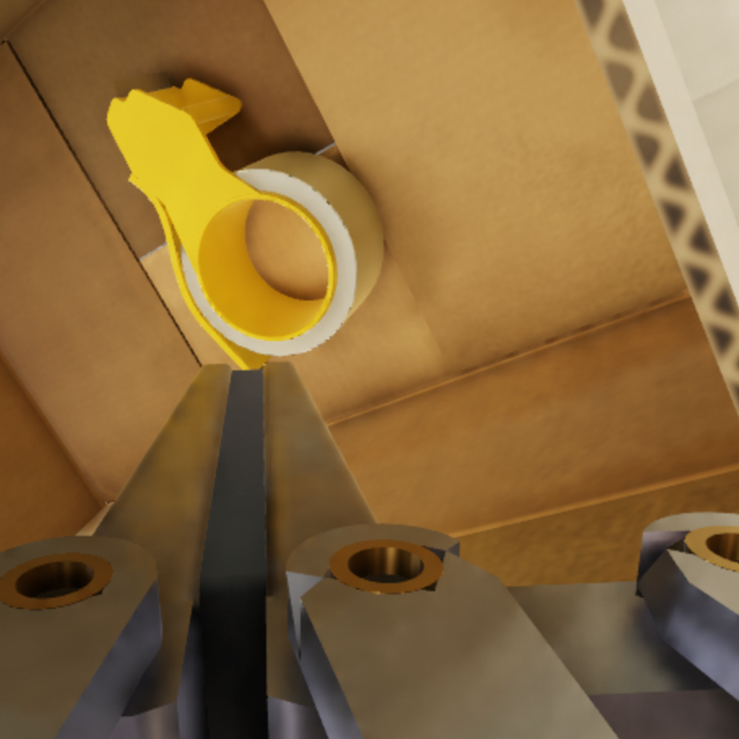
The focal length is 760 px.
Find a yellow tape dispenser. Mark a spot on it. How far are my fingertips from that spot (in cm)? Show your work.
Where the fingertips would meet: at (250, 439), depth ≈ 11.1 cm
Yellow tape dispenser: at (207, 211), depth ≈ 37.4 cm
Forward = object depth - fingertip depth = 37.4 - 11.1 = 26.3 cm
Right of the fingertips ≈ -3.2 cm
Down from the fingertips ≈ -10.6 cm
Distance = √(forward² + right² + down²) = √(26.3² + (-3.2)² + (-10.6)²) = 28.5 cm
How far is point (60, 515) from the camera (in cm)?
54.3
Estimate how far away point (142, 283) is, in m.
0.474
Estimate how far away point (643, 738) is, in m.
0.038
